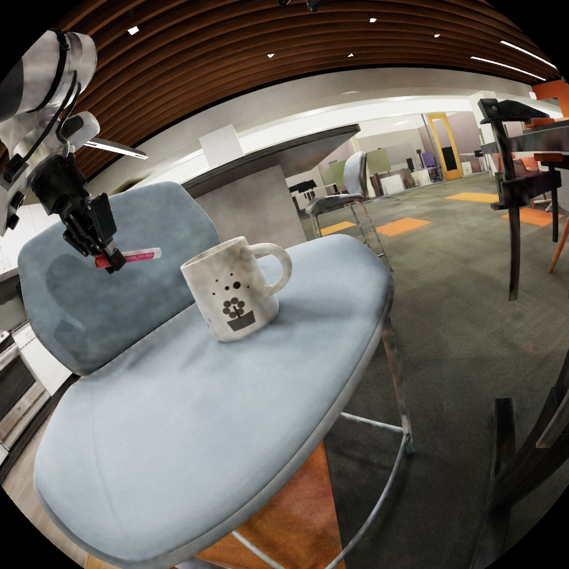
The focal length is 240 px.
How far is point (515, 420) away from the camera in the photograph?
0.396 metres

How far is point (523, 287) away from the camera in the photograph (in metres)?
0.847

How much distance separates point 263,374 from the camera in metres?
0.198

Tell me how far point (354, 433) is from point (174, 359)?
0.671m

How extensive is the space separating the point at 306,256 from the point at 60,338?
0.470 meters

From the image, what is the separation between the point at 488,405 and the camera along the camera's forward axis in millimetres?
507

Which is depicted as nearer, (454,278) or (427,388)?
(427,388)

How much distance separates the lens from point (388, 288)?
277 millimetres

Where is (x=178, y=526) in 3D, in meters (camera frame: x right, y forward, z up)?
(-0.062, 0.079, -0.143)

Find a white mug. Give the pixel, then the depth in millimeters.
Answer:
(244,286), 258 millimeters

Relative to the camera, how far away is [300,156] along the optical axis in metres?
1.168

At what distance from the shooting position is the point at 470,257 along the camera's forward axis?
1375 mm

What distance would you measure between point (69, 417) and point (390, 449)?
775 mm

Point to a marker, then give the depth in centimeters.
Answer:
[140, 256], 31.7 centimeters

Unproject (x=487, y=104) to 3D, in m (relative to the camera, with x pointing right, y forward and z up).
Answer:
(0.218, 0.137, 0.194)

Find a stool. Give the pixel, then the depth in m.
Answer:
[355, 171], 1.603 m

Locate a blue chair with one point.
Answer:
[208, 439]

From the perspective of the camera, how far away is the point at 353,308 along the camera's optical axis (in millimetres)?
248

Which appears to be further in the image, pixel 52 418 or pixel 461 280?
pixel 461 280

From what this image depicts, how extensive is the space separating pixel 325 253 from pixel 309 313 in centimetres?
12.4

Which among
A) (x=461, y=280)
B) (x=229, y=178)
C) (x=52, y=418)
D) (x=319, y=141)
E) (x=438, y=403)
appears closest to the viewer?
(x=52, y=418)
